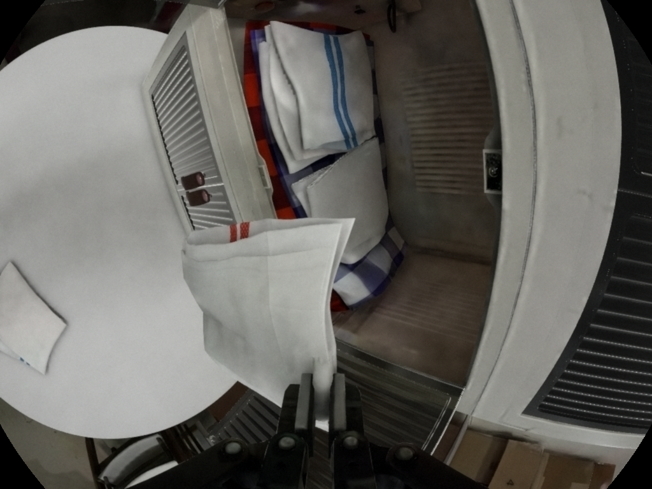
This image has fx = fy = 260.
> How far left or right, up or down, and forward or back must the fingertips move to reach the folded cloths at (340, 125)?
right 18 mm, up 170 mm, forward 178 mm
